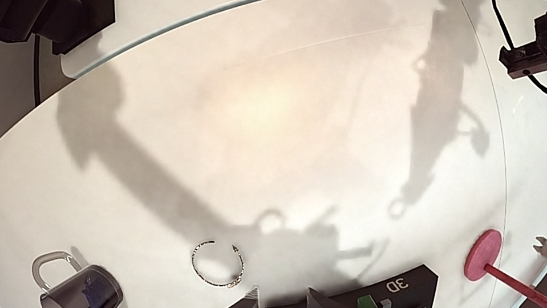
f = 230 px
By my estimate, the earring stand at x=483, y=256 is 19.6 cm from the camera.
To grasp the earring stand, the jaws have to slide right.
Seen from the gripper's frame, the fingertips reach the smoky glass mug by moving 20.3 cm left, 8.3 cm down and 2.1 cm forward.
The gap from the gripper tips to pixel x=296, y=268 is around 11.0 cm.
To bring the tool in line with pixel x=128, y=56, nudge it left.
Lining my fingers up with pixel x=248, y=194 takes a sideways move of 2.7 cm left.
